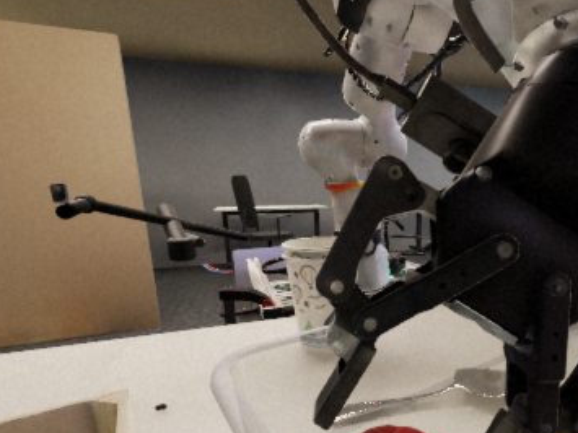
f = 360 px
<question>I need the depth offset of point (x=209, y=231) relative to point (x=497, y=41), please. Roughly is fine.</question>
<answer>33 in more distance.</answer>
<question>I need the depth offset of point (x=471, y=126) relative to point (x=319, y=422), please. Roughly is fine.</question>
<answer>3 in more distance.</answer>
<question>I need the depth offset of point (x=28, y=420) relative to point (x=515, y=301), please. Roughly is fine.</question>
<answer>4 in more distance.</answer>
